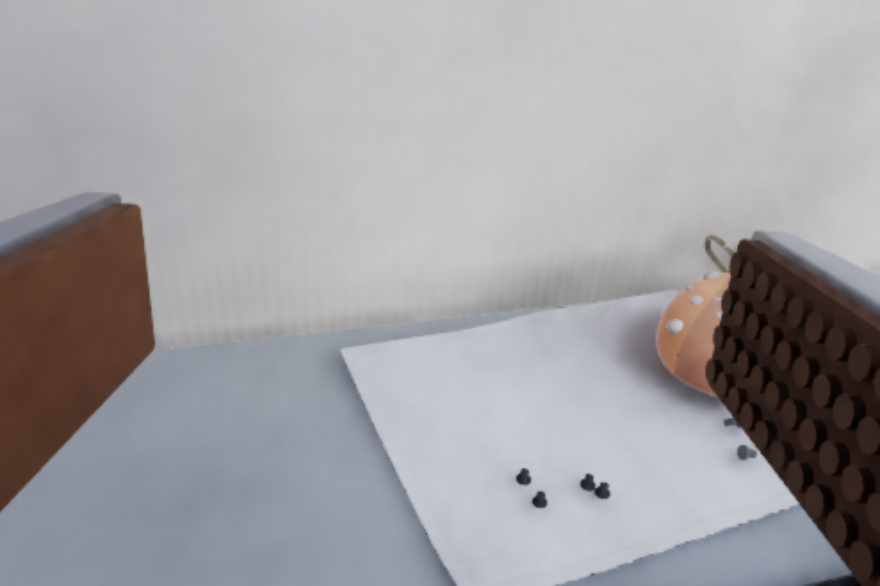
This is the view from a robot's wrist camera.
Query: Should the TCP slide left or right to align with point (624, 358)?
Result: Right
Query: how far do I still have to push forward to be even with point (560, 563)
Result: 6.5 cm
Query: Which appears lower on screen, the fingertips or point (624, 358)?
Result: Point (624, 358)
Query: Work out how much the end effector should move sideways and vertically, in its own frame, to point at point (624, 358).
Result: Right 7.8 cm, down 9.3 cm
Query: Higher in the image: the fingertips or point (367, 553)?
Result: The fingertips
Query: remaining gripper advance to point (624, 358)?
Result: 17.2 cm
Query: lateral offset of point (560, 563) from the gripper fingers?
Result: Right 3.7 cm
